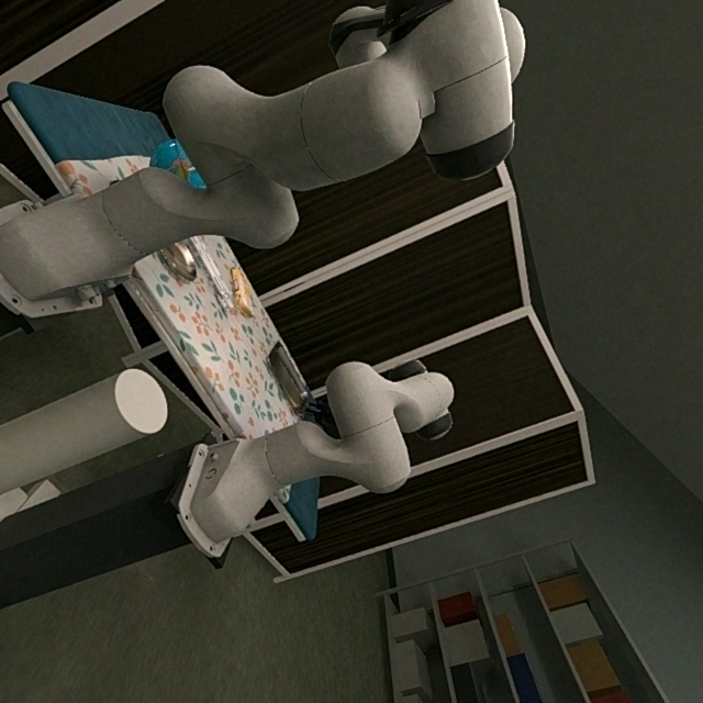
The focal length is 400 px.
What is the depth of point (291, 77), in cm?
139.5
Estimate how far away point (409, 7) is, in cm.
38.0
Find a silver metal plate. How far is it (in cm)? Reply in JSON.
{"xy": [187, 265], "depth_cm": 106.4}
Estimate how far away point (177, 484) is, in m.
0.708
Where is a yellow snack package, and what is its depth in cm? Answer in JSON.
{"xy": [242, 293], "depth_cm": 130.3}
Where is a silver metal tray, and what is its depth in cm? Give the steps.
Pixel: (297, 395)
Edges: (272, 349), (305, 411)
Apparent size = sqrt((305 - 272)**2 + (411 - 349)**2) = 70 px
Actual size ~ 26.4 cm
Distance = focal length * actual size / apparent size = 400 * 26.4 / 70 = 150.9 cm
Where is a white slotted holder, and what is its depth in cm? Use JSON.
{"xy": [197, 252], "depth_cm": 112.7}
